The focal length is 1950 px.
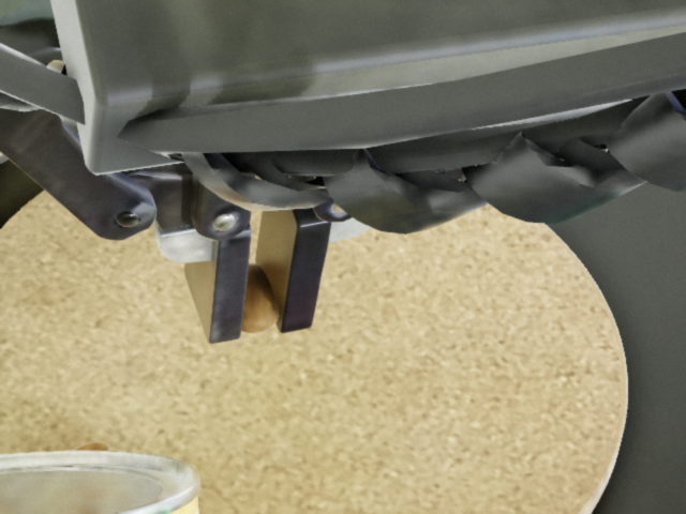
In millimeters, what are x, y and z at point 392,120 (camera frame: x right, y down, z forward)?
(5, -14, 193)

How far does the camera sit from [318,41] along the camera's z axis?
22.4 centimetres

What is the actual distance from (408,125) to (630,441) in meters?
0.338

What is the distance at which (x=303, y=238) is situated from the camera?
0.396m

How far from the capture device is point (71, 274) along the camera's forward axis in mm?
533

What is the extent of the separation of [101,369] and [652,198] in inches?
7.19

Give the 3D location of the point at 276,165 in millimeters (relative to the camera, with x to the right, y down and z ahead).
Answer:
(-7, -10, 215)

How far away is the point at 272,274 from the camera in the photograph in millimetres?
418

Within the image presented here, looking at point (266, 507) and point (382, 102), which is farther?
point (266, 507)

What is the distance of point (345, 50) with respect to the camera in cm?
22.4

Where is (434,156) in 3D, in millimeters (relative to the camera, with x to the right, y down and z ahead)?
(9, -10, 200)

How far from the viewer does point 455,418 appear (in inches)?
19.94

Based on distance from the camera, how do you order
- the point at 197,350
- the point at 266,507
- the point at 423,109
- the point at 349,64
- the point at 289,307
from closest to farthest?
the point at 423,109, the point at 349,64, the point at 289,307, the point at 266,507, the point at 197,350

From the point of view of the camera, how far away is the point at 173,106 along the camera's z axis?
220mm

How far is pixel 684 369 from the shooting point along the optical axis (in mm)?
538

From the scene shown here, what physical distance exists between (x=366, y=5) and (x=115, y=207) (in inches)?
5.83

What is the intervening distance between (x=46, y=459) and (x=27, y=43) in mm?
131

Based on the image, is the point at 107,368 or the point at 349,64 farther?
the point at 107,368

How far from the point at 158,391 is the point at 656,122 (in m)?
0.337

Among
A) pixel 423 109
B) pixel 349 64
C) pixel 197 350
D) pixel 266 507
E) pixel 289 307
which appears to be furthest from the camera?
pixel 197 350

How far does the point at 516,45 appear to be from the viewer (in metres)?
0.230

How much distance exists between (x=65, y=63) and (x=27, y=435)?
0.269 metres

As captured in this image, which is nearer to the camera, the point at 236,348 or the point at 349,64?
the point at 349,64
